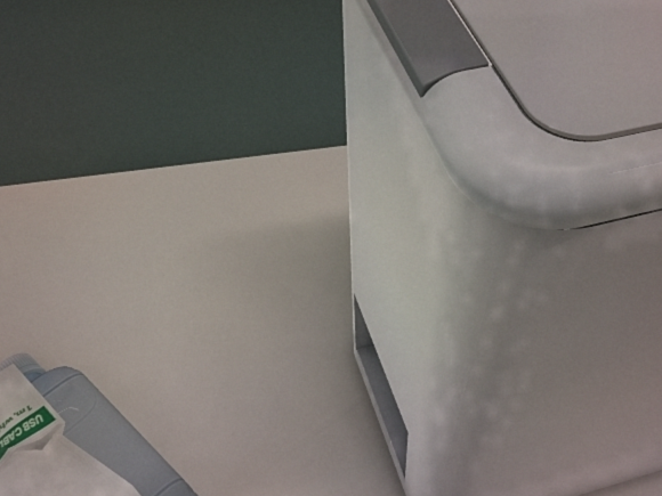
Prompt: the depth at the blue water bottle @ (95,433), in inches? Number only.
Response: 19.0

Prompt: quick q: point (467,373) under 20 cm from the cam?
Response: No

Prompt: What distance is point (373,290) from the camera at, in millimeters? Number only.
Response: 441

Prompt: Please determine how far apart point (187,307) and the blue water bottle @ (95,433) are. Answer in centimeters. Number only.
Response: 14.6

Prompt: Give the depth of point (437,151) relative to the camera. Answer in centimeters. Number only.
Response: 24.9

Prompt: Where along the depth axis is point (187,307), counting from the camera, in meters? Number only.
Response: 0.608

